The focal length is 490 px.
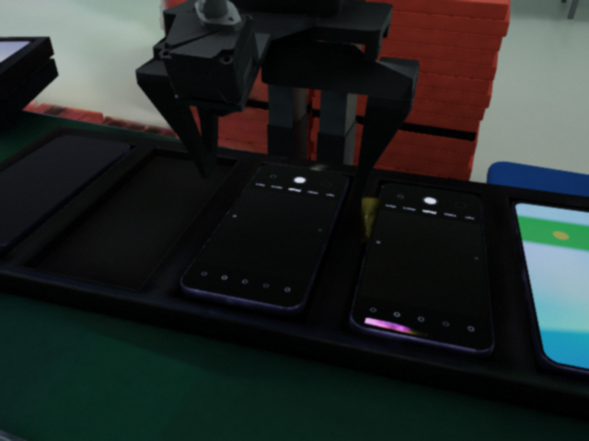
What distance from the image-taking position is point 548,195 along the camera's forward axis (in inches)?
14.97

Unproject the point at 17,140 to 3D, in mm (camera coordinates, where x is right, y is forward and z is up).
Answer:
(-278, 495, 81)

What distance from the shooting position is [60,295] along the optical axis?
0.979ft

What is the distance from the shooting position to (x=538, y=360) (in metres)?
0.250

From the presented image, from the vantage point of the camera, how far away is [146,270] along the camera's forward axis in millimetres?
317

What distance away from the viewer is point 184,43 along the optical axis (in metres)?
0.160

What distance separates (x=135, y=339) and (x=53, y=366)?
1.72 inches

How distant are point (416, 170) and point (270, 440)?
145.9cm

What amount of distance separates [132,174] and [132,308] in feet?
0.524

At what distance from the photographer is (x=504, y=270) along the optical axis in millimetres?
307

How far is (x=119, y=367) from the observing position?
10.54 inches

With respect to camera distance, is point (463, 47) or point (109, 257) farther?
point (463, 47)

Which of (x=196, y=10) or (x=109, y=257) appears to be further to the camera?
(x=109, y=257)

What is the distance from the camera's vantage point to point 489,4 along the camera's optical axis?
1.284 m

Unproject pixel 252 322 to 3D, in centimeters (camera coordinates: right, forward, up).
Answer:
(-2.3, 27.0, -5.5)

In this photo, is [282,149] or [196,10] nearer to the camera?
[196,10]

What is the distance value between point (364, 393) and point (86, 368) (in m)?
0.149
